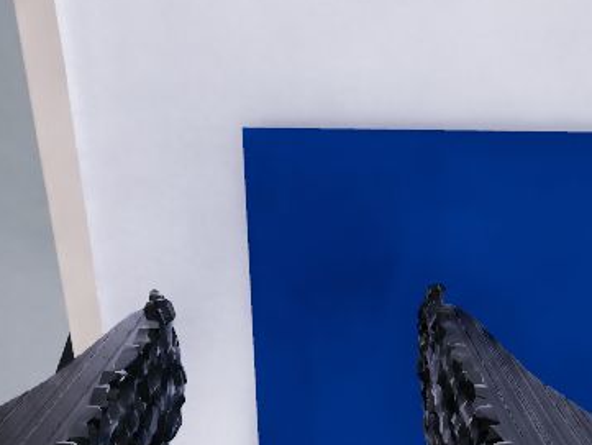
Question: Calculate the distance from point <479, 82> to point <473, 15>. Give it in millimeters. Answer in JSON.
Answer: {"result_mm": 10}

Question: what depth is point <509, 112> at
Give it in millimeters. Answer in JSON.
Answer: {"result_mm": 146}

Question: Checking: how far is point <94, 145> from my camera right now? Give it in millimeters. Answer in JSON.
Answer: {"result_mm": 151}

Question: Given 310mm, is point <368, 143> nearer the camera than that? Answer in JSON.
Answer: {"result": true}

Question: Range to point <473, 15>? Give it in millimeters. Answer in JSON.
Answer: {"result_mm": 139}

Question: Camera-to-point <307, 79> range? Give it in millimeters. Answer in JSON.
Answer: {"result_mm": 145}

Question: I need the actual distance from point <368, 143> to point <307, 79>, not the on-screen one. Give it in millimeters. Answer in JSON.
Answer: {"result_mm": 12}

